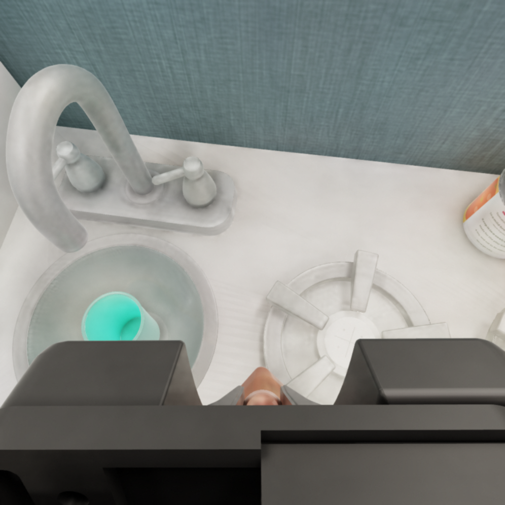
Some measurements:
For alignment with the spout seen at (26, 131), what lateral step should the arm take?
left: 10.5 cm
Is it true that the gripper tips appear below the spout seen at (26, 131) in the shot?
yes
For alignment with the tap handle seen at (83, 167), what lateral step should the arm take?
left: 14.0 cm
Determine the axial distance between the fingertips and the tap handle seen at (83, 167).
about 18.4 cm
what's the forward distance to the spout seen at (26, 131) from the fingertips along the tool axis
about 6.3 cm
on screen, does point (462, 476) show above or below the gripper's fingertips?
below
